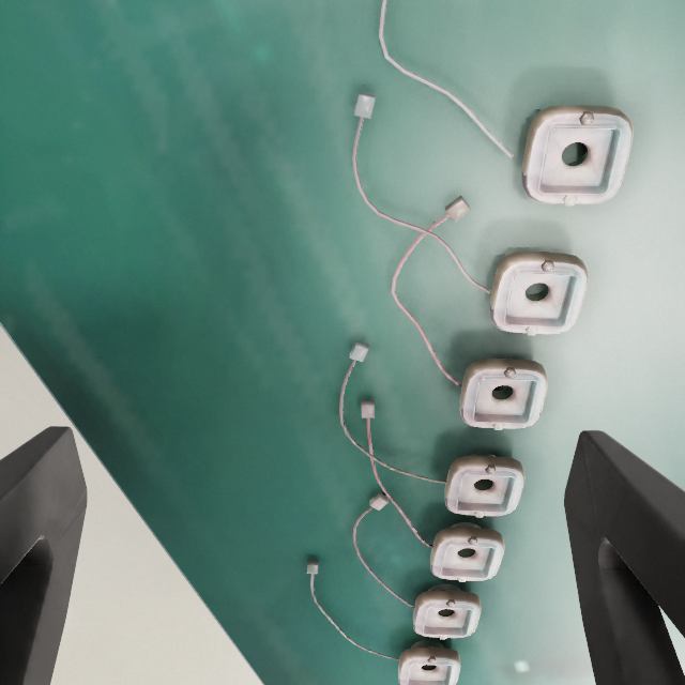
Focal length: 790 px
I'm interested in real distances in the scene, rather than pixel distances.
How far do you reckon the spot at pixel column 39, row 670 is from the spot at pixel column 43, row 557?
1.3 centimetres
Ranking the spot at pixel column 39, row 670 and the spot at pixel column 54, row 307 by distance from the camera, which comes out farther?
The spot at pixel column 54, row 307
What's the depth to the spot at pixel column 671, row 307?
23.3 centimetres
I want to know how far the spot at pixel column 301, row 318 is from the camera.
23.6 centimetres
Check whether the distance from the camera to the spot at pixel column 174, row 262 is below 10 centimetres. Return a boolean.
False
Is the spot at pixel column 583, row 273 less than 16 centimetres from the camera? Return a boolean.
False
Could you tell me how far apart the spot at pixel column 54, row 307 and the spot at pixel column 174, row 262 really are?
4.1 centimetres
Please report the distance between the lens and the spot at pixel column 43, row 557.
9.9 centimetres
